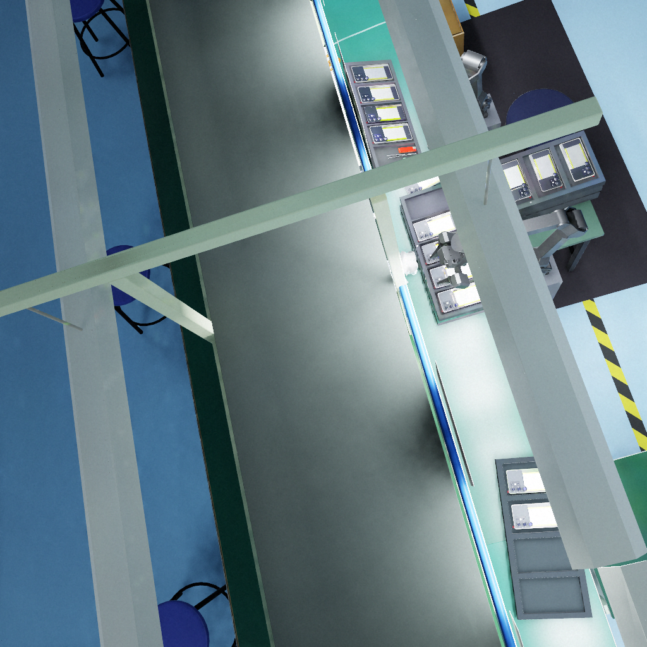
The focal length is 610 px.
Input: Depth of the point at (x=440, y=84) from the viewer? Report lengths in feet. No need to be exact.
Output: 5
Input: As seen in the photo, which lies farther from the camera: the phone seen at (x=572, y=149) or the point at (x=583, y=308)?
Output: point at (x=583, y=308)
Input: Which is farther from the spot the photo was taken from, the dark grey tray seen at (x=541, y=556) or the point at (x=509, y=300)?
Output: dark grey tray seen at (x=541, y=556)
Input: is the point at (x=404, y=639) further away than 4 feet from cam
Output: Yes.
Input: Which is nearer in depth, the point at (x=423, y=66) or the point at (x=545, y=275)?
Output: point at (x=423, y=66)
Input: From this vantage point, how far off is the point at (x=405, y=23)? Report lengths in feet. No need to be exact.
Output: 5
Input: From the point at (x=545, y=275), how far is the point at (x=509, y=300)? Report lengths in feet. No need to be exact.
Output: 3
